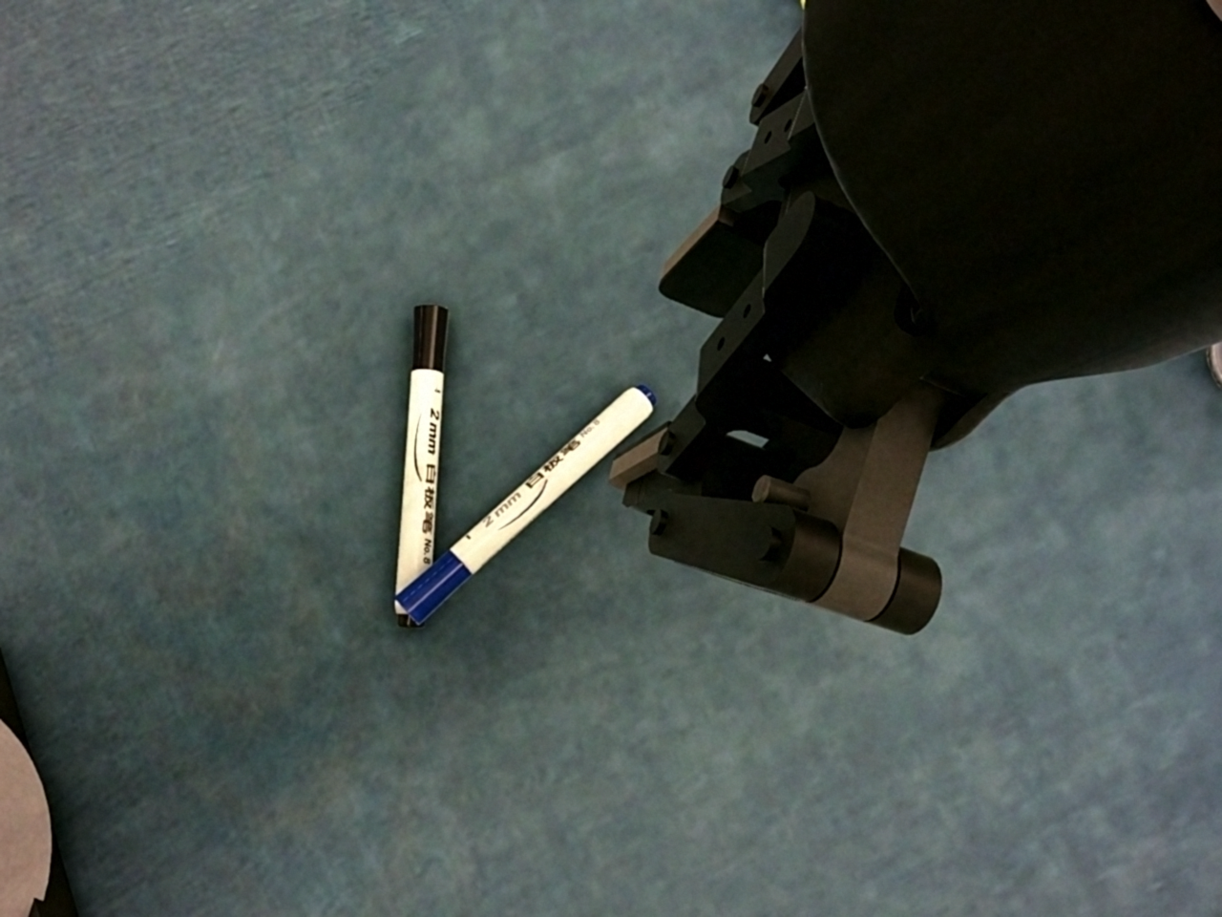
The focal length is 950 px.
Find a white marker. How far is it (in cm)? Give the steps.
Location: (476, 556)
Edges: (461, 561), (651, 391)
Size in the image = √((651 − 461)² + (561 − 391)²) = 255 px
Actual size ≈ 11.3 cm
Distance from the camera = focal length × actual size ÷ size in the image = 950 × 11.3 ÷ 255 = 42.1 cm
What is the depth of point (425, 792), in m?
0.412
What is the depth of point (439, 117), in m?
0.463
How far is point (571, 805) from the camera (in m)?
0.413
